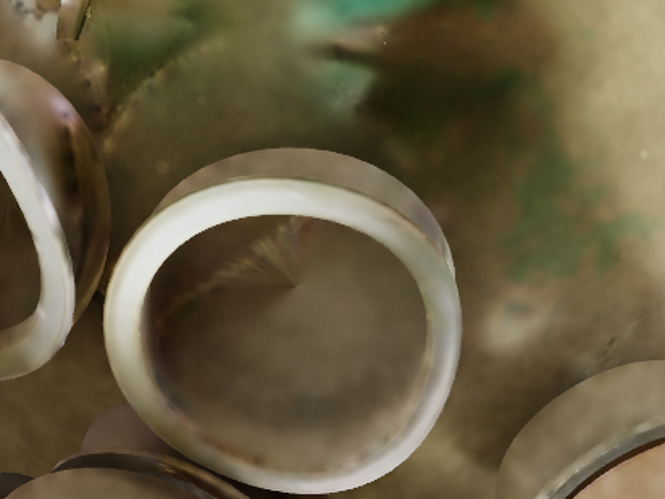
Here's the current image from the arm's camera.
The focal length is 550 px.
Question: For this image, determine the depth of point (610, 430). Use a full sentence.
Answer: The distance from the camera to point (610, 430) is 197 millimetres.

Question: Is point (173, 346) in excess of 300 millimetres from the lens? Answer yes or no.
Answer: no

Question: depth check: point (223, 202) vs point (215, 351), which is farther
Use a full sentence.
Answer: Of point (223, 202) and point (215, 351), the more distant from the viewpoint is point (215, 351).

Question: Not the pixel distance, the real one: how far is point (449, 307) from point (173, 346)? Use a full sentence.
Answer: A string stretched from point (449, 307) to point (173, 346) would measure 122 millimetres.

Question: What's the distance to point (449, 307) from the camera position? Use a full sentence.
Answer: The camera depth at point (449, 307) is 174 millimetres.

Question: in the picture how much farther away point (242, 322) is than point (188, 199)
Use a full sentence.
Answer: The front-to-back separation from point (188, 199) back to point (242, 322) is 80 millimetres.

